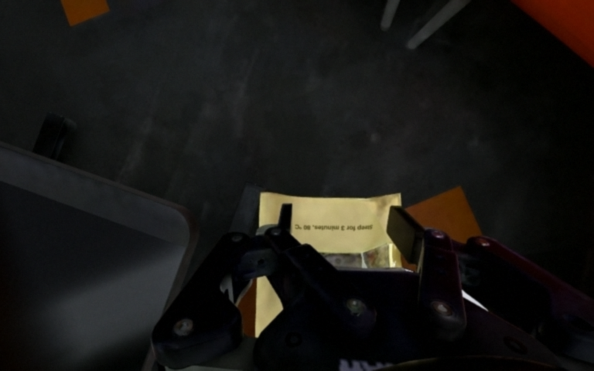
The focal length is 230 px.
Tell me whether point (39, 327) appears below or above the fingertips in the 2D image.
Below
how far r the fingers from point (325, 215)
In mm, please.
60 mm
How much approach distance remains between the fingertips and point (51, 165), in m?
0.013 m
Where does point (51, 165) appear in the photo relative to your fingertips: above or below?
Above
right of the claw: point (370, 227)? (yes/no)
Yes
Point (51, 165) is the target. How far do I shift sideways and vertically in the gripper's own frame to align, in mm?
Left 214 mm, then up 32 mm
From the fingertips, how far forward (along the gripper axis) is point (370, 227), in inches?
2.0 in
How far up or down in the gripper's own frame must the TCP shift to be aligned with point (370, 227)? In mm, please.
Down 41 mm
